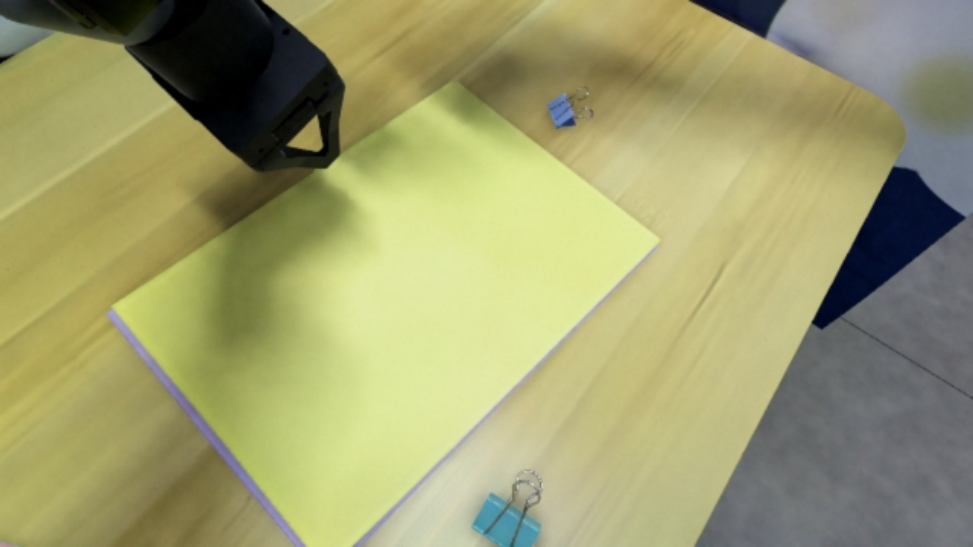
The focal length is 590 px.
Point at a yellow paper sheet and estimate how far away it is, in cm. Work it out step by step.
Position in the image: (435, 319)
Edge pixels: (219, 436), (558, 161)
Apparent span = √((558 - 219)² + (436 - 161)²) = 437 px
True span ≈ 29.2 cm
Distance = focal length · true span / apparent span = 590 · 29.2 / 437 = 39.4 cm
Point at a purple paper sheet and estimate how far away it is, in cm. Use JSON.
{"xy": [269, 506], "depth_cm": 31.8}
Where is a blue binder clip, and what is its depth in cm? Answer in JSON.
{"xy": [560, 108], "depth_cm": 46.8}
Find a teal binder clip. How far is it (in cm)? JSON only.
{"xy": [511, 523], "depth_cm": 31.2}
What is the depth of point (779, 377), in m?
0.378
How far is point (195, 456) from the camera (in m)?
0.329
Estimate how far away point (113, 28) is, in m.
0.194
